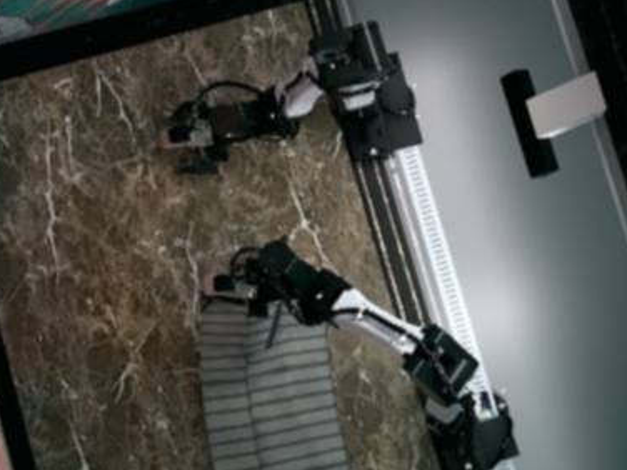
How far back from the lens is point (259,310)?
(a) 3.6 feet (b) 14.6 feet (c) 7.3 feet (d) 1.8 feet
(b)
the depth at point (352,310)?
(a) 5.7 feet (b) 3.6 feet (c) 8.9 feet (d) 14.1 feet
(d)
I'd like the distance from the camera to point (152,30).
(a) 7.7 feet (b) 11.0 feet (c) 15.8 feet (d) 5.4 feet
(c)
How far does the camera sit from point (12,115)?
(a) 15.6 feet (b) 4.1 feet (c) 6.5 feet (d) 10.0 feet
(a)
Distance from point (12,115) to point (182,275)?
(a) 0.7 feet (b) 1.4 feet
(b)
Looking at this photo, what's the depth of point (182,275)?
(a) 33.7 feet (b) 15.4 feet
(b)
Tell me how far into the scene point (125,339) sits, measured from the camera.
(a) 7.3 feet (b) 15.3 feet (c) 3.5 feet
(b)
